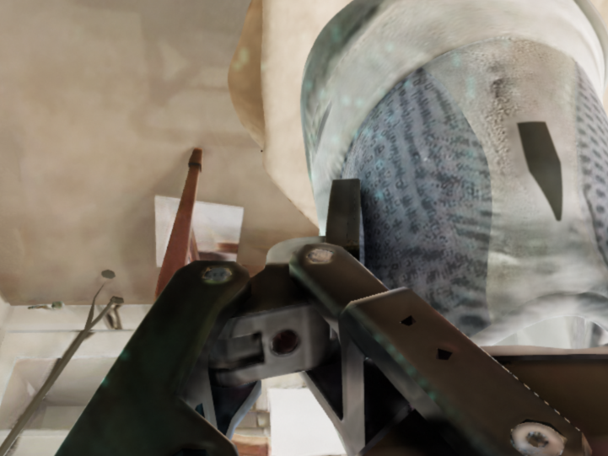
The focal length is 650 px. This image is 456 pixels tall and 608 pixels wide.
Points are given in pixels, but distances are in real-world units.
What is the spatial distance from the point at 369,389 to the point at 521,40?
0.298 ft

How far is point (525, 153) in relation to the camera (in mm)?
127

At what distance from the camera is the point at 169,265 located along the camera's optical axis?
126.7 cm

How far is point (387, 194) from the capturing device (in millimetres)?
146

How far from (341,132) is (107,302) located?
1.947 metres

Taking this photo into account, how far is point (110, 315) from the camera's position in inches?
78.40

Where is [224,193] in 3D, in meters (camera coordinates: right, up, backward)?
(-0.194, 0.085, -1.638)

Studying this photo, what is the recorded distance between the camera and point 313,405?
1418 mm

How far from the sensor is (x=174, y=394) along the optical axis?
89mm

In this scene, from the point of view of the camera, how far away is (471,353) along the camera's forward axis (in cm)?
8.6

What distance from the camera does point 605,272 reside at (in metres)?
0.121

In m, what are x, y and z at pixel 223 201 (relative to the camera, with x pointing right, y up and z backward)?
(-0.199, 0.065, -1.660)

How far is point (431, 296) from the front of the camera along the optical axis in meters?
0.128

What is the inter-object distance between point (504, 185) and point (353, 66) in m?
0.060

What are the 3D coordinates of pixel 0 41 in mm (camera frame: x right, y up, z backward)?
(-597, 367, -1340)

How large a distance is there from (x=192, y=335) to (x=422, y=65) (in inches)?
3.46

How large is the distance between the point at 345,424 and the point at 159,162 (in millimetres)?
1508
